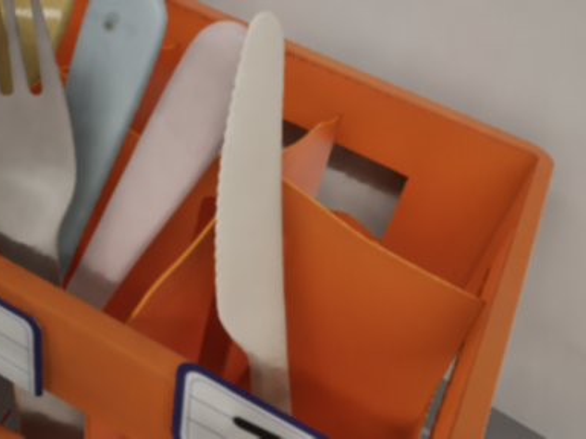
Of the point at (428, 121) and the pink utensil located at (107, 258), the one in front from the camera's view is the pink utensil located at (107, 258).
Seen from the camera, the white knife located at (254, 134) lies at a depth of 14.9 cm.
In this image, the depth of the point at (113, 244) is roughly 17.3 cm.
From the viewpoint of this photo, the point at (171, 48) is 22.6 cm away.
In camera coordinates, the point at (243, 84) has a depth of 14.5 cm.
